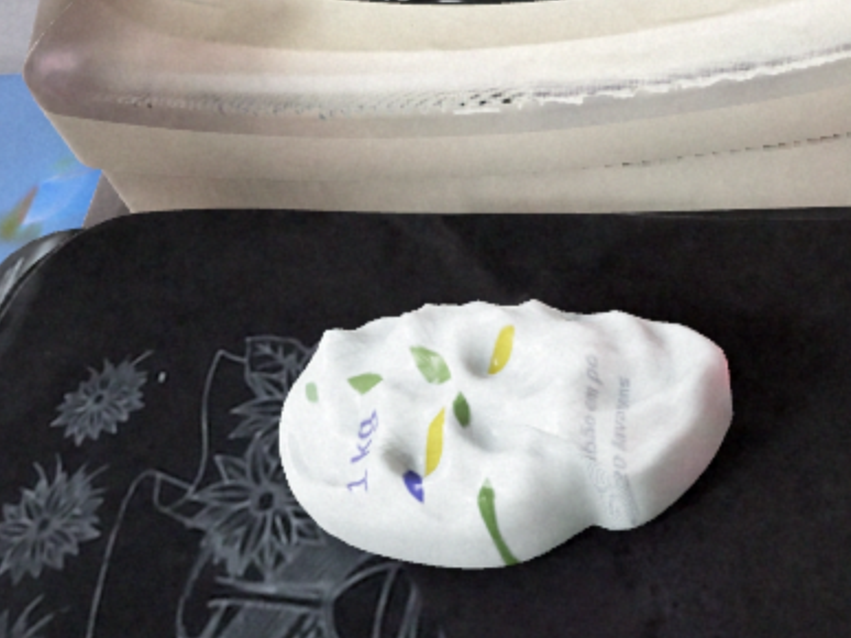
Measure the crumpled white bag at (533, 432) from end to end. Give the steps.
True size ≈ 13.8 cm
Opposite edges: (279, 442), (729, 425)
Apparent size = √((729 − 279)² + (442 − 425)²) = 450 px
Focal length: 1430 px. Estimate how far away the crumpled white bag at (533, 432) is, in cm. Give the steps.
Depth = focal length × true size ÷ apparent size = 1430 × 13.8 ÷ 450 = 43.9 cm
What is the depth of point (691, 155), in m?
0.70
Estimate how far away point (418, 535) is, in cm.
42.2
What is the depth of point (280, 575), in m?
0.45
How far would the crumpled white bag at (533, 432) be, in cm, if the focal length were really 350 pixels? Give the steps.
Depth = focal length × true size ÷ apparent size = 350 × 13.8 ÷ 450 = 10.7 cm
